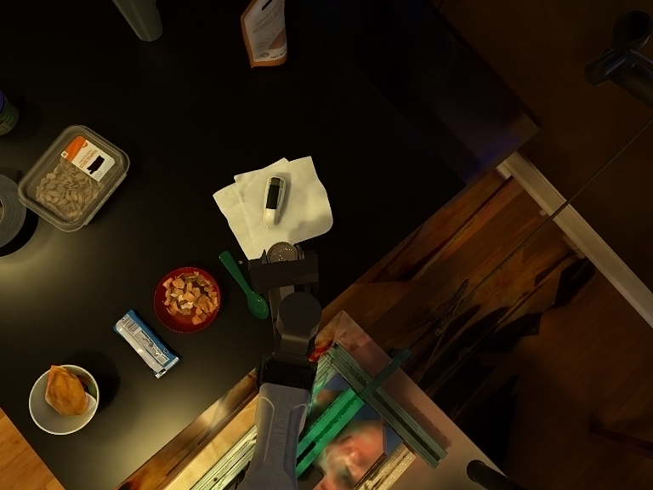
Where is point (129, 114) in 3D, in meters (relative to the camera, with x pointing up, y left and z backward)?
(0.269, 0.406, -0.984)

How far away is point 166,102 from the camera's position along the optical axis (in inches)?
39.17

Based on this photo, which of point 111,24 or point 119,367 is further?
point 111,24

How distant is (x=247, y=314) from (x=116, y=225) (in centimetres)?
31.2

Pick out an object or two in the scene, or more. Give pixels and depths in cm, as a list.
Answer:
- clear plastic food container (61,168): 88.4 cm
- white scrub brush (275,185): 90.7 cm
- flat oval food (68,389): 82.7 cm

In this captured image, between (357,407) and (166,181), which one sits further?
(166,181)

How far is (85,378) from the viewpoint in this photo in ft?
2.83

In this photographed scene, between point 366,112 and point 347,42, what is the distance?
0.46 metres

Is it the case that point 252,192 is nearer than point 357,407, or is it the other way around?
point 357,407

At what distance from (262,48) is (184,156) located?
268mm

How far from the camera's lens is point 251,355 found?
0.91m

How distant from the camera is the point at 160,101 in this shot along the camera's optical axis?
994 mm

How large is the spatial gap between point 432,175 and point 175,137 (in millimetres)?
541

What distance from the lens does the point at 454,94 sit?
1373 mm

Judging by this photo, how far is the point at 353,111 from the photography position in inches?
40.38

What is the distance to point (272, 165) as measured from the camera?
986 millimetres

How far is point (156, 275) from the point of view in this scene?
0.93m

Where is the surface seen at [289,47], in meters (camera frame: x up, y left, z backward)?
(0.432, 0.081, -1.041)
